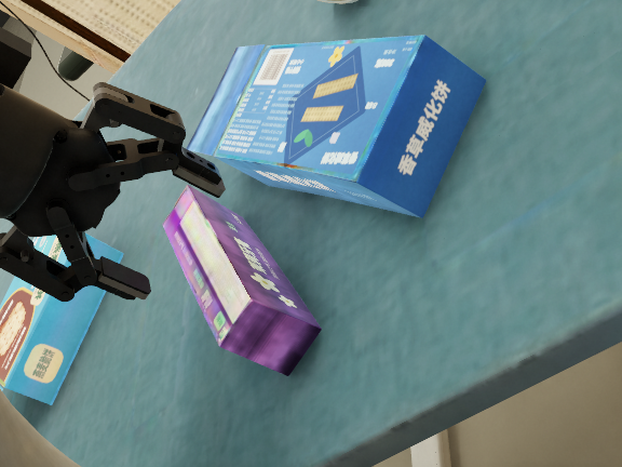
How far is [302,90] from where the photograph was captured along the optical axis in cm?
67.0

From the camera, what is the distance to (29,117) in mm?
573

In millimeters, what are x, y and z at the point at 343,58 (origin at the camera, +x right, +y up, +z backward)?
(22, 116, -642)

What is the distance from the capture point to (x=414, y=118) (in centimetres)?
57.6

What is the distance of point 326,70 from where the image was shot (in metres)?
0.654

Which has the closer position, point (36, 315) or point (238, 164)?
point (238, 164)

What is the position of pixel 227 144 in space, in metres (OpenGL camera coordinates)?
(-0.064, 0.068, -0.733)

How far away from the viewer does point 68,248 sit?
622 mm

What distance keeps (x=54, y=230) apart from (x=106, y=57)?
61.84 inches

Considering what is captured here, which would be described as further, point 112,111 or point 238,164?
point 238,164

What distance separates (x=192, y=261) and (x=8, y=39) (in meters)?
0.193

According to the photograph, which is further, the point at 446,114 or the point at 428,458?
the point at 428,458

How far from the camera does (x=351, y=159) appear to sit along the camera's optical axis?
0.578m

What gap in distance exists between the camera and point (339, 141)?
599mm

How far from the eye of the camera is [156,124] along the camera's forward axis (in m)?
0.596

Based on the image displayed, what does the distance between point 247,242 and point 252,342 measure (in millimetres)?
118

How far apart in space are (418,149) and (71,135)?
211mm
